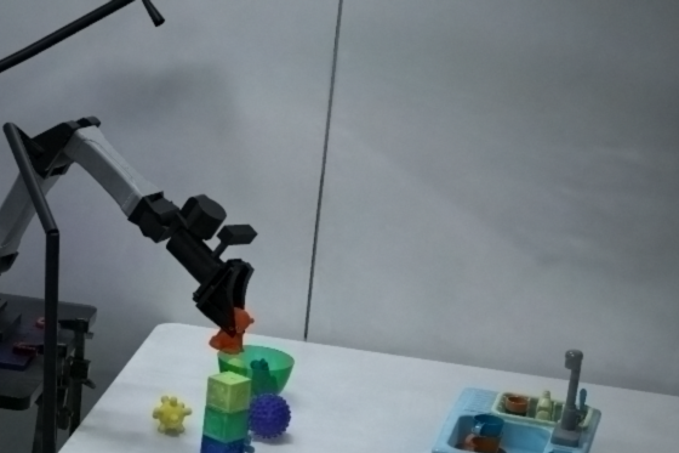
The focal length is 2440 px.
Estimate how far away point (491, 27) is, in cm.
492.3
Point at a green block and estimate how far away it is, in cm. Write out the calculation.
Location: (215, 424)
Opposite edges: (203, 423), (247, 427)
Apparent size = √((247 − 203)² + (427 − 423)²) = 44 px
True size ≈ 7.5 cm
Depth = focal length × true size / apparent size = 2440 × 7.5 / 44 = 415.9 cm
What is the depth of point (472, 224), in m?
5.05
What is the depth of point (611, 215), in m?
4.99
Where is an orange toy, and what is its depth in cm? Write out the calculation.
Location: (223, 345)
Opposite edges: (222, 352), (249, 316)
Apparent size = √((249 − 222)² + (352 − 316)²) = 45 px
True size ≈ 7.9 cm
Depth = focal length × true size / apparent size = 2440 × 7.9 / 45 = 428.4 cm
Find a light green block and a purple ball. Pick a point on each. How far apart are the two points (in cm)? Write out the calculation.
Light green block: pixel (223, 388), depth ≈ 418.3 cm
Purple ball: pixel (270, 424), depth ≈ 452.8 cm
Difference in the image plane ≈ 10.9 cm
Depth difference = 452.8 − 418.3 = 34.5 cm
Straight-line distance = √(difference in the image plane² + depth difference²) = √(10.9² + 34.5²) = 36.2 cm
